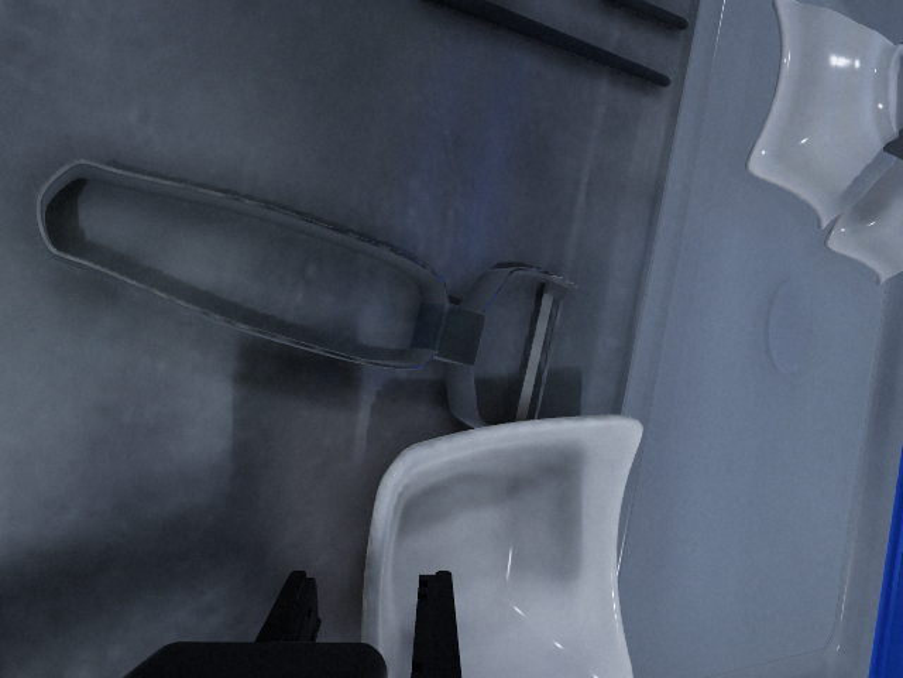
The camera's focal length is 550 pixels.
Question: If I wanted my jaws lined up with the grey peeler, how far would I slide sideways, in cm?
Answer: right: 2.1 centimetres

Question: I'm aiming for the black chopstick located at (536, 33): left or right from here?
Answer: right

Question: Nearest to the fingers out of the spot at (598, 454) and the spot at (508, 205)?
Answer: the spot at (598, 454)

Question: Tell me the distance from the viewpoint to the grey peeler. Use cm.
Answer: around 15.0 centimetres

Question: how much do we shift the wrist sideways to center the fingers on the spot at (58, 23)
Use cm.
Answer: left: 5.8 centimetres

Question: in gripper-cam coordinates, is the black chopstick located at (536, 33) an up move or a down move?
Answer: up

